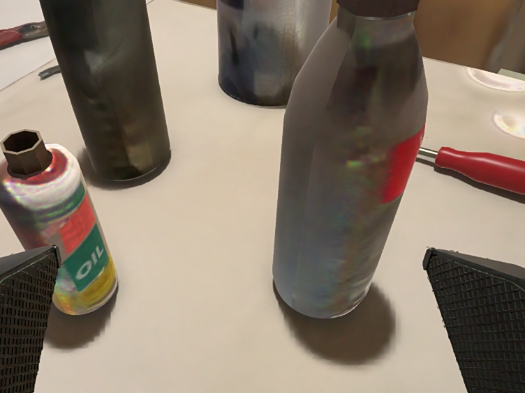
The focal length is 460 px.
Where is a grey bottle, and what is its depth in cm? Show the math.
Pixel: (352, 169)
Edges: (282, 134), (418, 150)
Span in pixels = √((418 - 282)² + (150 - 134)²) = 137 px
True span ≈ 5.8 cm
Distance from the camera = focal length × true span / span in pixels = 460 × 5.8 / 137 = 19.5 cm
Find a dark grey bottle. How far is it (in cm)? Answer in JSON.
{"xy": [107, 18], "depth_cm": 29.1}
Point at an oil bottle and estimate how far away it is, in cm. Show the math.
Pixel: (47, 186)
Edges: (19, 240), (92, 199)
Span in pixels = √((92 - 19)² + (240 - 199)²) = 84 px
True span ≈ 4.3 cm
Distance from the camera = focal length × true span / span in pixels = 460 × 4.3 / 84 = 23.5 cm
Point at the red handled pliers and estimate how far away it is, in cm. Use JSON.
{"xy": [22, 31], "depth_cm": 57.1}
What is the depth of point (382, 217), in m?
0.218
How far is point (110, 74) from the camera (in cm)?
31.3
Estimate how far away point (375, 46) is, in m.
0.167
